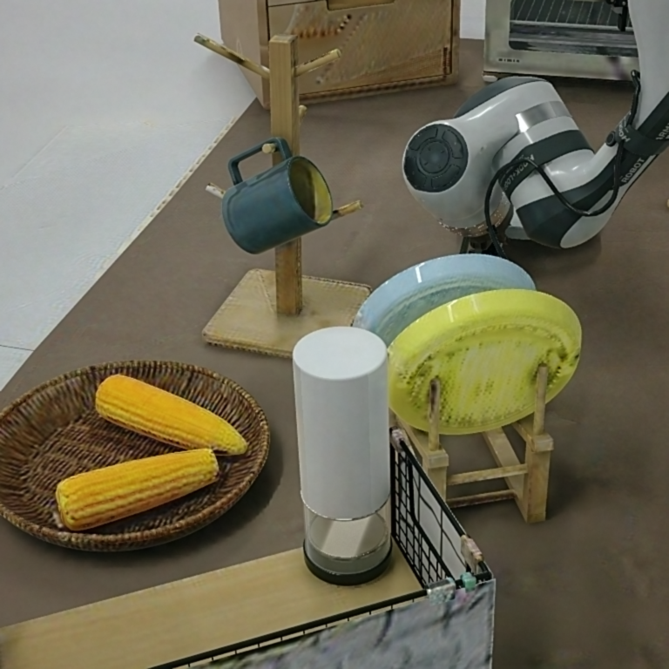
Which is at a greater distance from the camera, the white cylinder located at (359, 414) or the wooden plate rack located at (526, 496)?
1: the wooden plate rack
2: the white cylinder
1
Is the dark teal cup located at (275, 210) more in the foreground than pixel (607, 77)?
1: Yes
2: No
1
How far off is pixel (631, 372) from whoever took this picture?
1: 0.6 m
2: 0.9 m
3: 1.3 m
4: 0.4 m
3
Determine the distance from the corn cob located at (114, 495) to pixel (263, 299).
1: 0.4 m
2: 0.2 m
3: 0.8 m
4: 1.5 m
1
